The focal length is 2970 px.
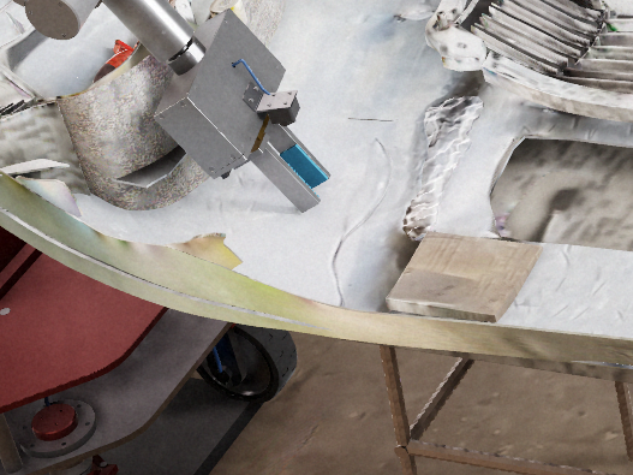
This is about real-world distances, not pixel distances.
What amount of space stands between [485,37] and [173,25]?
0.33 m

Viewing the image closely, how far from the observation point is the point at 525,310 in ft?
8.44

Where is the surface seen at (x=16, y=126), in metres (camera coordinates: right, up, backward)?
(-0.269, 0.099, -2.664)

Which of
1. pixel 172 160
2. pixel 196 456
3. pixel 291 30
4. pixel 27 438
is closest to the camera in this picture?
pixel 172 160

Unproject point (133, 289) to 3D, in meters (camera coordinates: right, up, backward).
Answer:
(-0.161, -0.046, -2.624)

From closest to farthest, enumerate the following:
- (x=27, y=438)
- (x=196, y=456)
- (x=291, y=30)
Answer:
(x=291, y=30), (x=27, y=438), (x=196, y=456)

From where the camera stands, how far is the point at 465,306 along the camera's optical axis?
8.461 feet

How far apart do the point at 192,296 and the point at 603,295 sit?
35.8 centimetres

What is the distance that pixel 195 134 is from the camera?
2673 millimetres

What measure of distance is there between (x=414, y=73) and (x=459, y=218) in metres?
0.25

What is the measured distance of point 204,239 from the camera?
8.446ft

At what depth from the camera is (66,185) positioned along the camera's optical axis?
272.3 centimetres

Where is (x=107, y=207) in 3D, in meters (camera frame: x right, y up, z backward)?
(-0.192, 0.028, -2.733)

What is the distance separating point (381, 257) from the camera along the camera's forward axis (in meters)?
2.70

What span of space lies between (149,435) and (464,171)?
861 mm

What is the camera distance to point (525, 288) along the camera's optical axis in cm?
260.4

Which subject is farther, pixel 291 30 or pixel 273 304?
pixel 291 30

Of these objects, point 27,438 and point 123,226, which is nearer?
point 123,226

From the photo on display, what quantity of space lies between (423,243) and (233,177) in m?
0.23

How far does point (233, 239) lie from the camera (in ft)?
8.95

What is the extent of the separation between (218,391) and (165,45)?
0.92 metres

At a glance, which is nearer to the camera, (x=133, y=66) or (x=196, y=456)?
(x=133, y=66)

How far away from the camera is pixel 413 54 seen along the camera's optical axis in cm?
294.1
